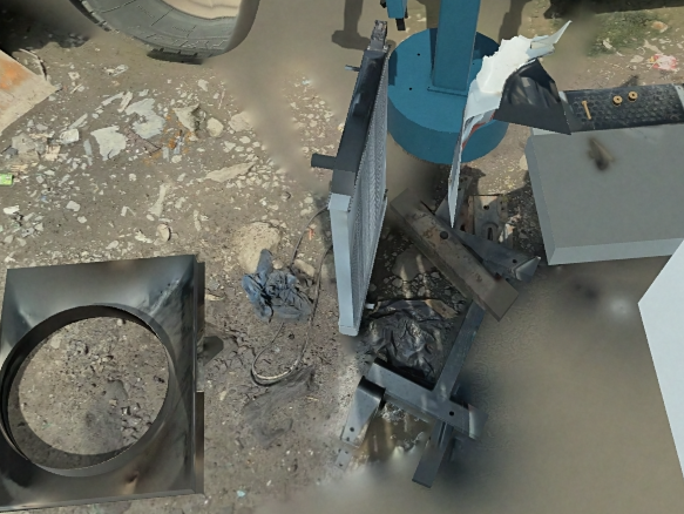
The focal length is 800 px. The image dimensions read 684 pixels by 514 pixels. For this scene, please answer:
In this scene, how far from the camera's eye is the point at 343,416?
2.890 m

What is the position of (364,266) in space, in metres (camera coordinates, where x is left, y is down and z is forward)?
(-0.084, 0.037, 2.981)

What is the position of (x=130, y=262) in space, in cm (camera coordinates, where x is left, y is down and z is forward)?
(82.5, 2.1, 317.8)

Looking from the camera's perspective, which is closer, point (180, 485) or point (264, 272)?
point (180, 485)

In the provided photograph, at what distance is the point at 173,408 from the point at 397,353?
0.842m

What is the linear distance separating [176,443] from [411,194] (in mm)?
1308

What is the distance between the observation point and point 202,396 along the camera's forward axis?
299.8 cm

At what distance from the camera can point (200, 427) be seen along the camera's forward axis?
9.656 feet

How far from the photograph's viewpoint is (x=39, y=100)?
3521mm

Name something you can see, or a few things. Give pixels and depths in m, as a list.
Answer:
- rusty flat metal bar (488,291): 3.038 m
- black plastic sheet (403,343): 3.040 m
- jagged white shell (503,59): 2.183 m

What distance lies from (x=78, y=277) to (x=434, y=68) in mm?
1620

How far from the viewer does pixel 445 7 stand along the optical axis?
2.867 m

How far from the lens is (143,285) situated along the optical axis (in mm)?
3133

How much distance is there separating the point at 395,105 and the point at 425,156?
10.37 inches

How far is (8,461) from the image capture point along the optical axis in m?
2.840

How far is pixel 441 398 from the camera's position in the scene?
2911 millimetres

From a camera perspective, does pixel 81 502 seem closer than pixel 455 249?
Yes

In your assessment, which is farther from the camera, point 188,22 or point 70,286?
point 188,22
